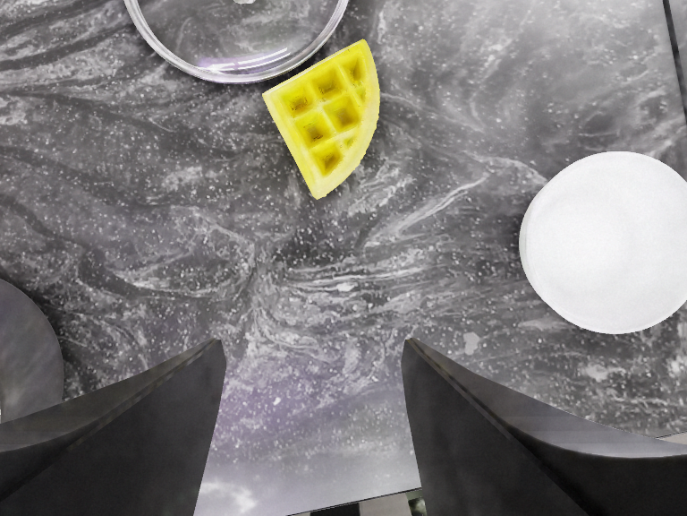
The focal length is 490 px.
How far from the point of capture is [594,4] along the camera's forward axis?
1.199ft

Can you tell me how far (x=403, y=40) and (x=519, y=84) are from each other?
0.091 metres

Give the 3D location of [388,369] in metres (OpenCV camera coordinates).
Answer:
(0.034, 0.084, 0.371)

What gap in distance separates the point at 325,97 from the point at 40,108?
21.5 centimetres

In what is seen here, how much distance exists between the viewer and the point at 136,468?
0.244ft

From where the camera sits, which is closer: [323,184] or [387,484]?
[323,184]

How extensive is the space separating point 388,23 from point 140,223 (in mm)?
236

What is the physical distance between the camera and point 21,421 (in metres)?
0.063

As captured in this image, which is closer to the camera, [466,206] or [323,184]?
[323,184]

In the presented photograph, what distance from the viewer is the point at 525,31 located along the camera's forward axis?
36.5 cm

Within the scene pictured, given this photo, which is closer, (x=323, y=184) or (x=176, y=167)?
(x=323, y=184)

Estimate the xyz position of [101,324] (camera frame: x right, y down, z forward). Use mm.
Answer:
(-183, 50, 366)

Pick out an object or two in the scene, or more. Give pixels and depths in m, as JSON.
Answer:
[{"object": "yellow wedge", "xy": [343, 86], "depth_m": 0.331}, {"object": "white bowl", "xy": [597, 245], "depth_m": 0.369}]

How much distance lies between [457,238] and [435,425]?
284 mm

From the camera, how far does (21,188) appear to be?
36.2cm

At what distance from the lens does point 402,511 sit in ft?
4.774

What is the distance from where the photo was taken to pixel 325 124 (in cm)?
33.4

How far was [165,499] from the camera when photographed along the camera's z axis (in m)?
0.088
